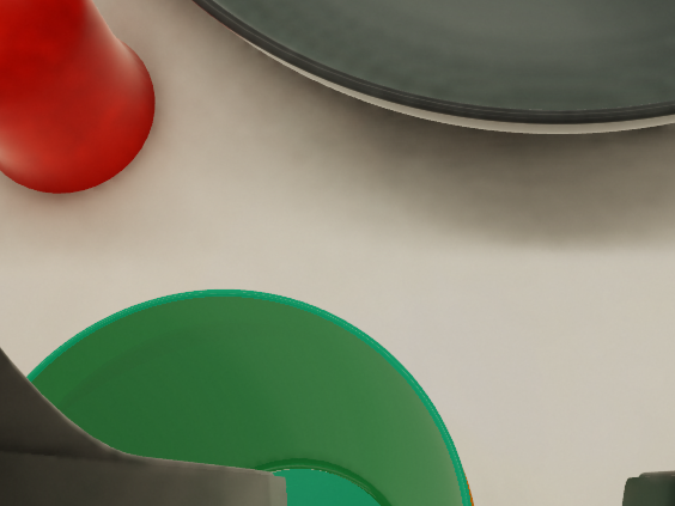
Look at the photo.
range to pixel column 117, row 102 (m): 0.287
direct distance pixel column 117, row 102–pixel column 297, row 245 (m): 0.054
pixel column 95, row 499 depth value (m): 0.047
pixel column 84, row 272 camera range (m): 0.293
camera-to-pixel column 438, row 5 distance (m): 0.296
